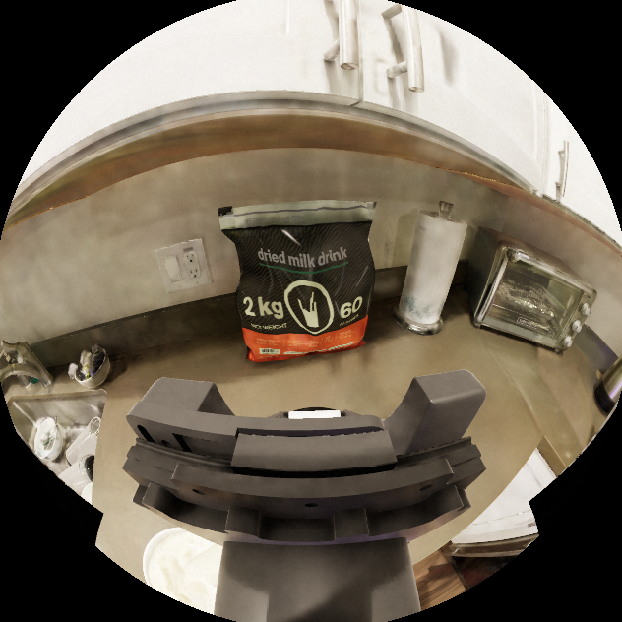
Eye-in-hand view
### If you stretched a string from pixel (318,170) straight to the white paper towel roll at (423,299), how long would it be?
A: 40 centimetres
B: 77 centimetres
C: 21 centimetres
A

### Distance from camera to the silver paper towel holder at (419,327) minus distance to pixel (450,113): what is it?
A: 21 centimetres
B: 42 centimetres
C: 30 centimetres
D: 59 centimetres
B

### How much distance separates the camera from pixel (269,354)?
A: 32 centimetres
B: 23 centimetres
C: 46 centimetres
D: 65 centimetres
C

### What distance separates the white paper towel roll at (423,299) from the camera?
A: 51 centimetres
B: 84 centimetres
A

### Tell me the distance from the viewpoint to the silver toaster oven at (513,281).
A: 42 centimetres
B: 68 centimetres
A

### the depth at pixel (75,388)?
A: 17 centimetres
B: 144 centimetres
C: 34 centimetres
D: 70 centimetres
C

